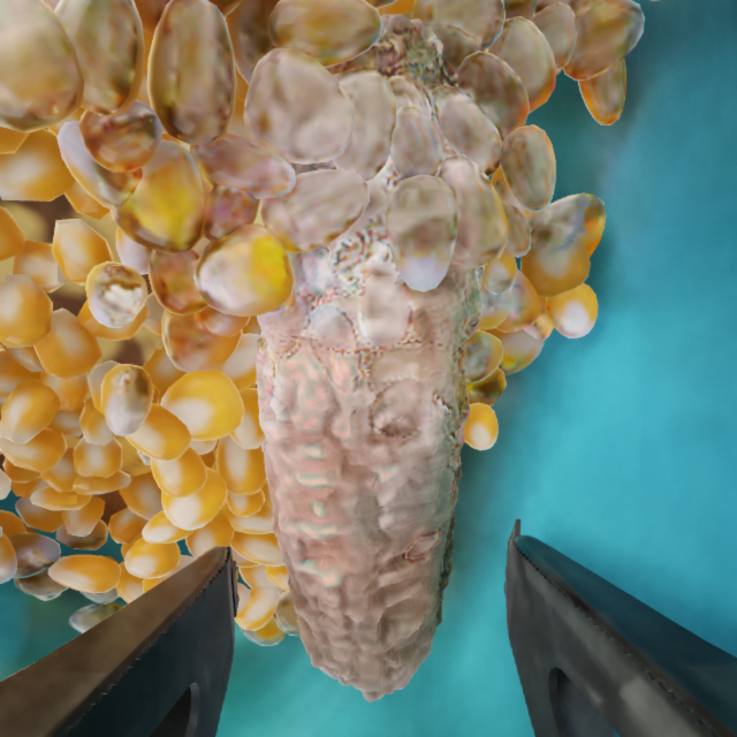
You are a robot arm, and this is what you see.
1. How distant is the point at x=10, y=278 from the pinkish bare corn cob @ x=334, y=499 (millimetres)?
About 50mm.
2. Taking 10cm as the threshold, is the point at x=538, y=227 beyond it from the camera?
Nope.
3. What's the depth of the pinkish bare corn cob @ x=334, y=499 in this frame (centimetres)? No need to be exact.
About 7cm.
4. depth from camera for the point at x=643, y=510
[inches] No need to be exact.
About 3in.
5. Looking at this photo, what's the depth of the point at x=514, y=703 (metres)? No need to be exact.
About 0.08m.
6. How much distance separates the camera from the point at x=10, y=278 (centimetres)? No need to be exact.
About 6cm.
